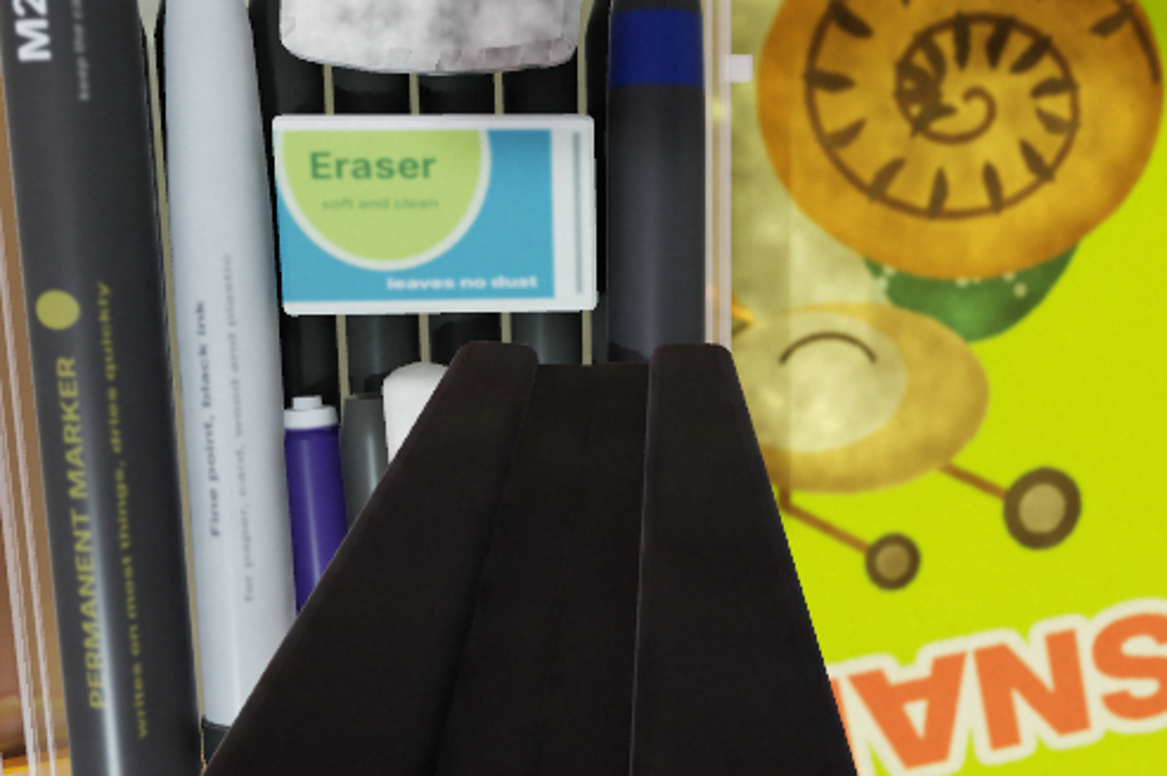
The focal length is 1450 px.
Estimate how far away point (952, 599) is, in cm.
20.4
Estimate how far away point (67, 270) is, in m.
0.157
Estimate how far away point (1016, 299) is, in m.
0.196
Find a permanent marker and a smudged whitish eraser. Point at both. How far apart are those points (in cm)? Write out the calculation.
Permanent marker: at (147, 715), depth ~ 16.8 cm
Smudged whitish eraser: at (486, 15), depth ~ 16.3 cm
Offset across the image ~ 8.8 cm
Depth offset = 16.8 - 16.3 = 0.5 cm
Distance = sqrt(offset across the image**2 + depth offset**2) = sqrt(8.8**2 + 0.5**2) = 8.8 cm
